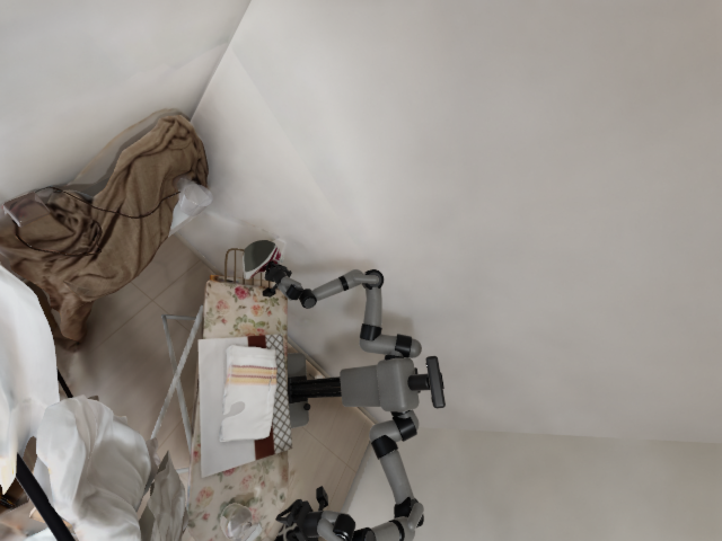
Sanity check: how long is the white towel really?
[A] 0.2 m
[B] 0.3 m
B

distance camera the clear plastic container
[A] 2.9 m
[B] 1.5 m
B

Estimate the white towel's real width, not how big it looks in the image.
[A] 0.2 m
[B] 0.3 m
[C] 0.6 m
A

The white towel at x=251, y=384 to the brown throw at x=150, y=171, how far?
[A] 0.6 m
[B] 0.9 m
B

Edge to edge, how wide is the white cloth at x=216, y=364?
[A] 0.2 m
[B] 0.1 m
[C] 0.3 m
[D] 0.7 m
C

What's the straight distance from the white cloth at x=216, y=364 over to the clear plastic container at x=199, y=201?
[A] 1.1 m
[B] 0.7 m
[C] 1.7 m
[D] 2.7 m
B

